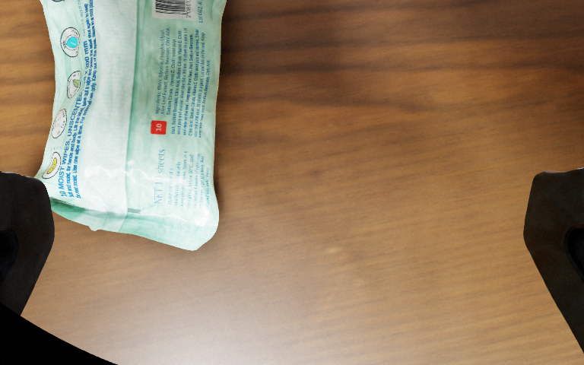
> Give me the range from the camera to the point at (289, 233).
It's 7.7 inches away.
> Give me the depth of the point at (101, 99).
The point at (101, 99) sits about 6.5 inches away.
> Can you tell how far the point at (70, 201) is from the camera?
The camera is 6.8 inches from the point at (70, 201).
